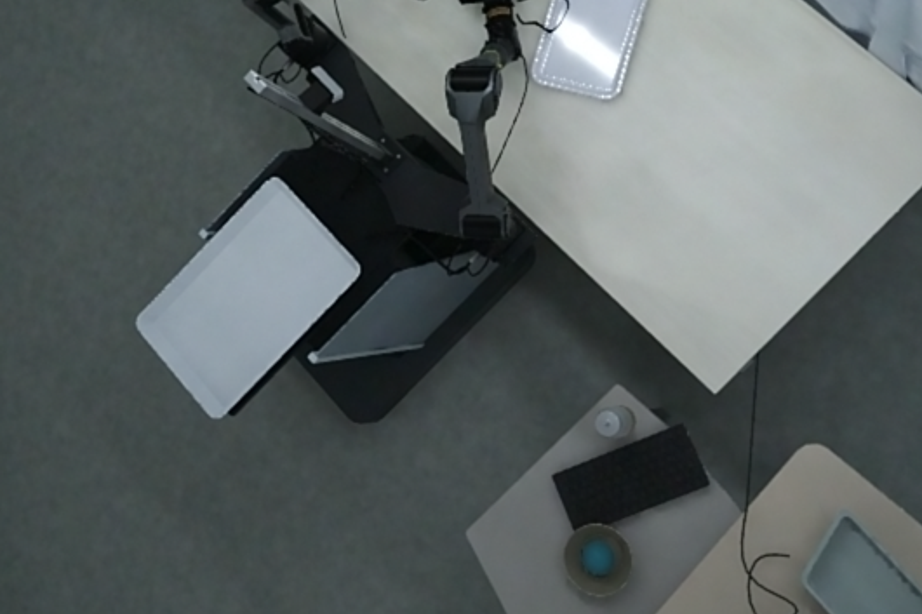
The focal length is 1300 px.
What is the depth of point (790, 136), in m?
2.536
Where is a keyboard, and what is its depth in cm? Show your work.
Pixel: (672, 467)
Endpoints: (564, 506), (697, 453)
Apparent span = √((697 − 564)² + (506 − 453)²) = 143 px
Physical span ≈ 29.1 cm
Distance from the camera = focal length × physical span / apparent span = 1300 × 29.1 / 143 = 264.5 cm
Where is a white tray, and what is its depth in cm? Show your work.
Pixel: (587, 44)
Endpoints: (546, 19), (633, 44)
Apparent span = √((633 − 546)² + (44 − 19)²) = 91 px
Physical span ≈ 19.2 cm
Distance from the camera = focal length × physical span / apparent span = 1300 × 19.2 / 91 = 274.3 cm
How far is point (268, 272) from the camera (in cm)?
282.4
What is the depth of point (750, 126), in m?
2.564
